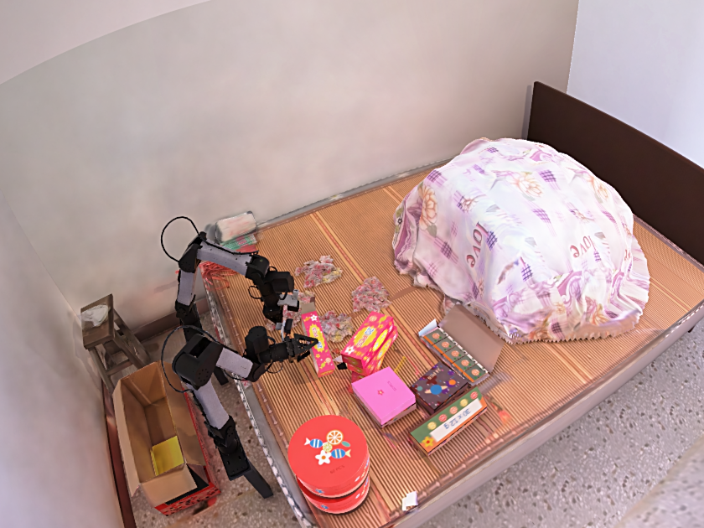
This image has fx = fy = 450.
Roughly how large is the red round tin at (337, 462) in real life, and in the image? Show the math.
Actual span ≈ 21.4 cm
Edges: (300, 425), (361, 486)
Span in the image = √((361 - 300)² + (486 - 425)²) = 86 px
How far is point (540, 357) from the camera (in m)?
1.525
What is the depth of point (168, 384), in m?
1.563
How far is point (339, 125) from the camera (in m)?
2.014
